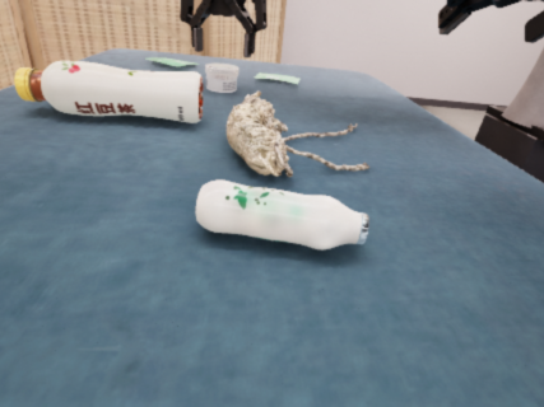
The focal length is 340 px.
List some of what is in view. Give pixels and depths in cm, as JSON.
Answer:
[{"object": "coiled rope", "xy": [245, 131], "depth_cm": 33.9}, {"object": "small white bottle", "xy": [242, 202], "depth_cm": 23.0}, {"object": "round plastic container", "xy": [229, 83], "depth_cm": 60.4}]

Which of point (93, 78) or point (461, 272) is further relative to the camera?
point (93, 78)

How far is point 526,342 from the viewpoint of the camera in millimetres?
196

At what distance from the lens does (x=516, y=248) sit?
0.278m

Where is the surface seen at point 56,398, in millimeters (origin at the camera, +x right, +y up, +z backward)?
(-89, -81, -141)

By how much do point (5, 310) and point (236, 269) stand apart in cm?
12.4

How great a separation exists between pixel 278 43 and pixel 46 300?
1451 mm

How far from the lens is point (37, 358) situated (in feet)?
0.507

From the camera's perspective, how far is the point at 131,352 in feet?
0.532

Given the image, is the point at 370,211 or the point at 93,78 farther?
the point at 93,78

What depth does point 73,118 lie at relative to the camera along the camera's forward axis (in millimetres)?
420

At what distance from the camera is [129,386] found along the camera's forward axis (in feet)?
0.488

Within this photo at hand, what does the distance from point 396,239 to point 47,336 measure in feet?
0.770

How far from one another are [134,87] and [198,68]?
1.364 feet

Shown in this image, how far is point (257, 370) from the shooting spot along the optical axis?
16.2 cm

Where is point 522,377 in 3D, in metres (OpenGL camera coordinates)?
(0.127, -0.088, -0.177)

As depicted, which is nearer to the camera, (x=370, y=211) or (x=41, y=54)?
(x=370, y=211)

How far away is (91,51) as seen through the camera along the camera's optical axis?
101.7 centimetres
